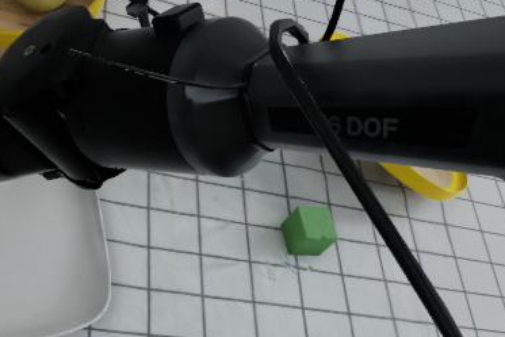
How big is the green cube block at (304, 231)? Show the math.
Actual span ≈ 4.5 cm
Edge pixels: (284, 237), (332, 224)
Span in the image = sqrt((332 - 284)^2 + (237 - 224)^2) = 50 px
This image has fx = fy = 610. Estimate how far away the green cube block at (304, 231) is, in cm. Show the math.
Depth = focal length * actual span / span in the image = 610 * 4.5 / 50 = 54.9 cm
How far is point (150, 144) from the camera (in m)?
0.22
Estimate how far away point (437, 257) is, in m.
0.62
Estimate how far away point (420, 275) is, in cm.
15.3
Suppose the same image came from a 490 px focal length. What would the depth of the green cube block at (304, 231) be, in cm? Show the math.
Depth = focal length * actual span / span in the image = 490 * 4.5 / 50 = 44.1 cm
